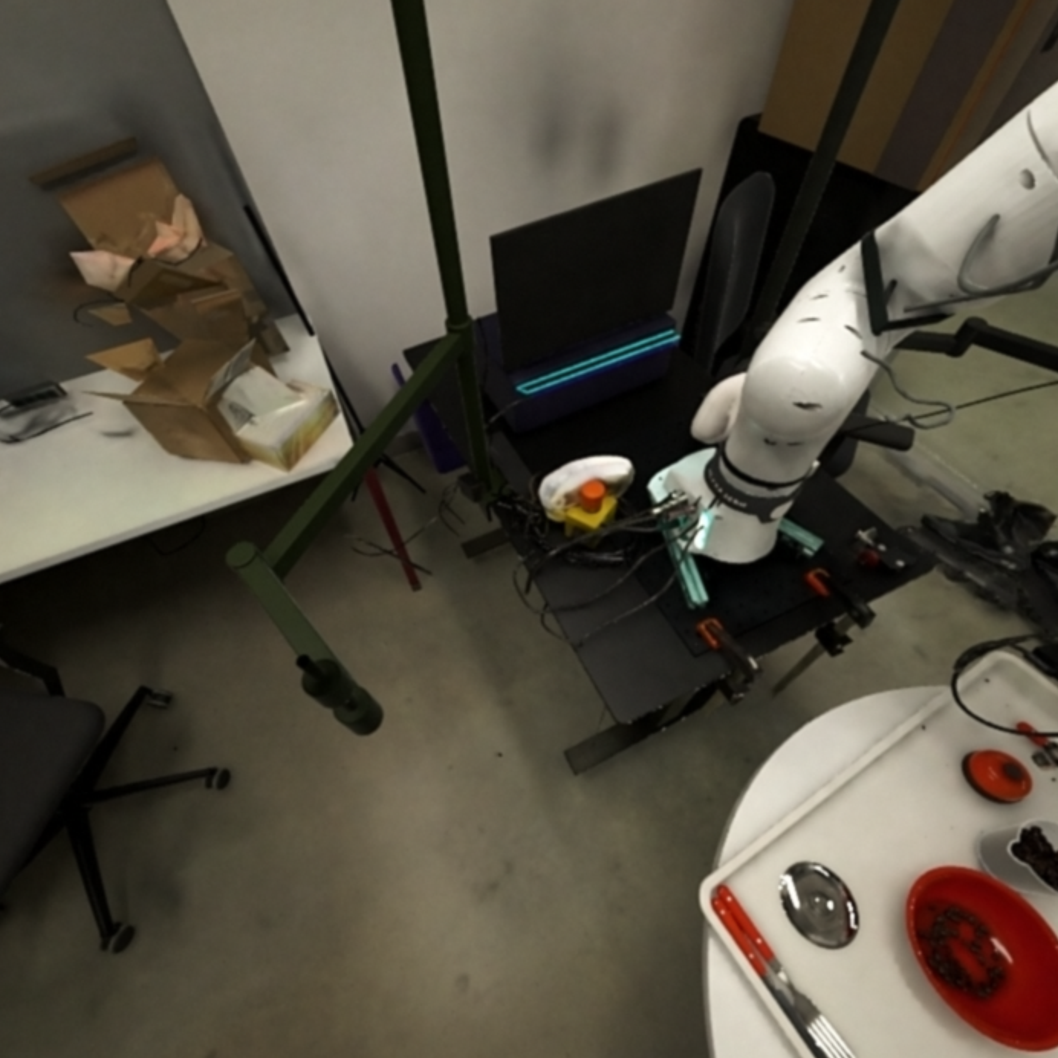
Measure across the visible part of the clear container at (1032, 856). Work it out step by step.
True span ≈ 9.3 cm
Edge pixels: (1026, 892), (1039, 817)
Apparent span = √((1039 - 1026)² + (892 - 817)²) = 76 px
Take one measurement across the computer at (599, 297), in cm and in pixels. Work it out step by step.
True span ≈ 30.9 cm
Edge pixels: (571, 209), (620, 362)
Apparent span = √((620 - 571)² + (362 - 209)²) = 161 px
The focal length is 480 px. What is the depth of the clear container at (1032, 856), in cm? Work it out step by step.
Distance from the camera = focal length × true span / apparent span = 480 × 9.3 / 76 = 58.7 cm
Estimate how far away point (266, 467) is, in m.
1.201
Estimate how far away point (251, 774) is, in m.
1.483
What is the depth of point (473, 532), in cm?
192.8
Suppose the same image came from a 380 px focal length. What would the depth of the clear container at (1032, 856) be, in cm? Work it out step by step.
Distance from the camera = focal length × true span / apparent span = 380 × 9.3 / 76 = 46.5 cm
